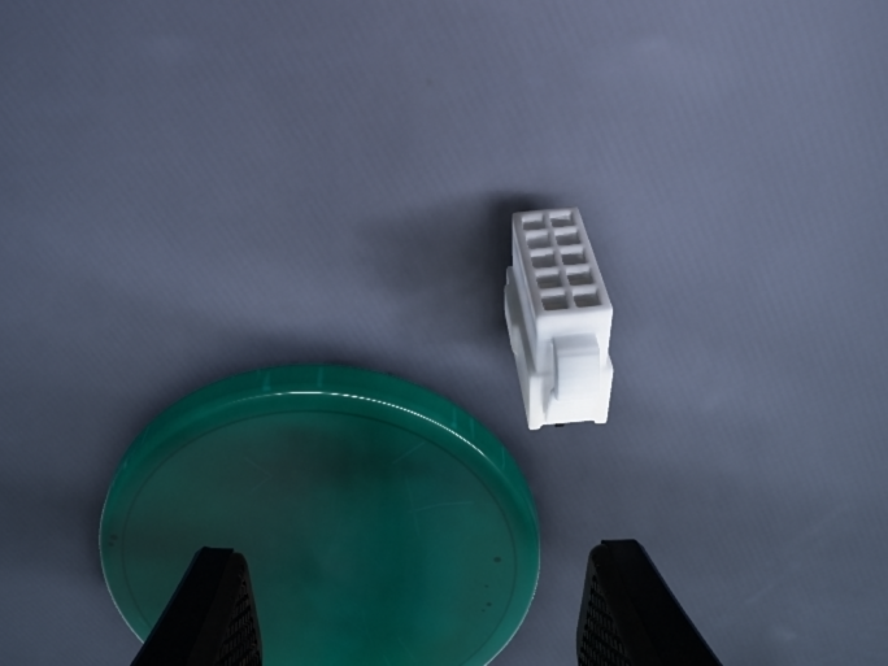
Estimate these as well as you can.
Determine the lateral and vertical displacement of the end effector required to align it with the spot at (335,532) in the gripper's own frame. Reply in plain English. The in-plane displacement from the gripper axis to the spot at (335,532) amounts to 1.4 cm left and 3.0 cm down.
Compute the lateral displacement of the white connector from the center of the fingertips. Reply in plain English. From here, 1.8 cm right.
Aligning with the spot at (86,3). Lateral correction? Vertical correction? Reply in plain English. Move 4.8 cm left and 6.5 cm up to align with the spot at (86,3).
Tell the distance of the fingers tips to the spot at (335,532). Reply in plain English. The spot at (335,532) is 4.8 cm away.
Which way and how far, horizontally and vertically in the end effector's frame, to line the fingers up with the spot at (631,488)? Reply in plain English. To center the spot at (631,488) on the tool axis, the gripper moves 4.4 cm right and 2.4 cm down.
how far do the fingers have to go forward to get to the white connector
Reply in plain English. 1.7 cm more.
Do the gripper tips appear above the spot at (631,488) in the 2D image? No.
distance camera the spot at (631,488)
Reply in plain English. Its depth is about 14.7 cm.
